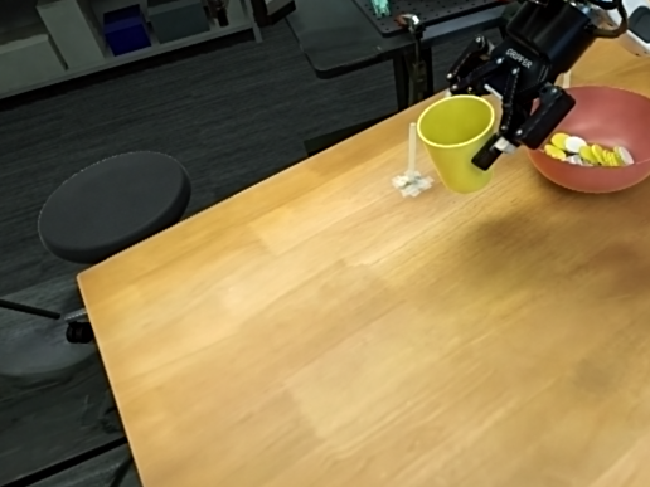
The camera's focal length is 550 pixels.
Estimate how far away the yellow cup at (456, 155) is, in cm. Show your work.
Physical size ≈ 10.1 cm
Edge pixels: (456, 95), (456, 192)
Size in pixels = 192 - 95 = 97 px
Distance from the camera = focal length · physical size / size in pixels = 550 · 10.1 / 97 = 57.3 cm
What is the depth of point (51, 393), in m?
1.453
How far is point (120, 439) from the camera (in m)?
1.136
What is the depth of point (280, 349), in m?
0.559
